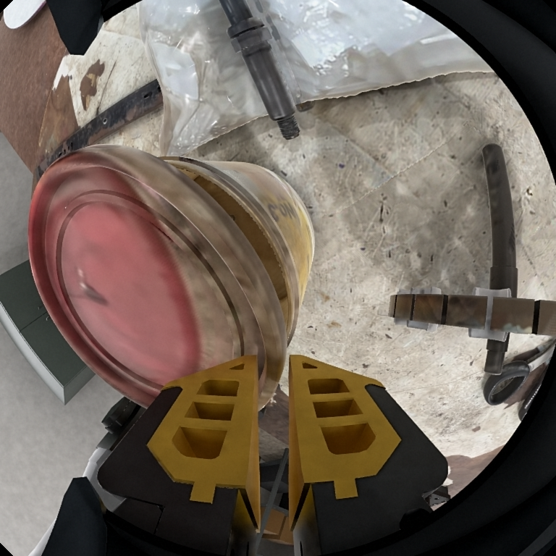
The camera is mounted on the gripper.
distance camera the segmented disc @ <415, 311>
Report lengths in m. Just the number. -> 0.113
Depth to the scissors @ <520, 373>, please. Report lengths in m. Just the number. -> 0.188
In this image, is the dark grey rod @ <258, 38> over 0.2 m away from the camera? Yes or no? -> No
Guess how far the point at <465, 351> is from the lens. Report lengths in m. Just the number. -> 0.216
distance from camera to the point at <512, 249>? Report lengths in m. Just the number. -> 0.119
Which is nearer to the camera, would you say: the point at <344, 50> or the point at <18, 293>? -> point at <344, 50>
